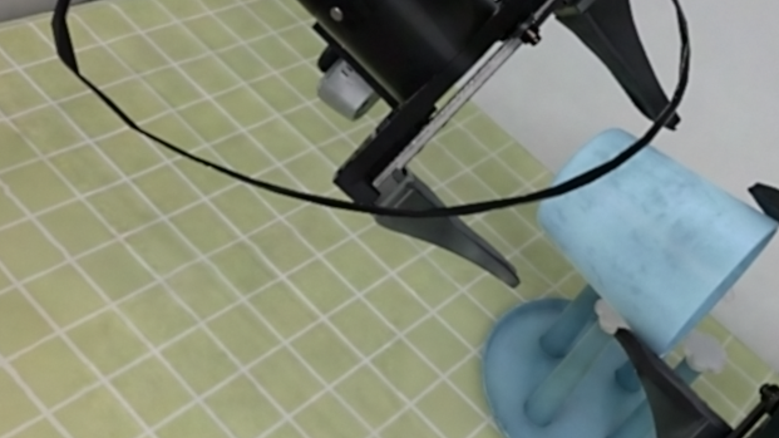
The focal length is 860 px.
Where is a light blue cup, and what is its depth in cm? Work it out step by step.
Location: (657, 247)
Endpoints: (593, 288), (704, 176)
Size in pixels = √((704 − 593)² + (288 − 176)²) = 158 px
Actual size ≈ 6.6 cm
Depth = focal length × actual size / size in pixels = 860 × 6.6 / 158 = 35.9 cm
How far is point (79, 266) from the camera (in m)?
0.616
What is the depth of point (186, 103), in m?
0.758
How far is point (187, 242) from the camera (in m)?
0.662
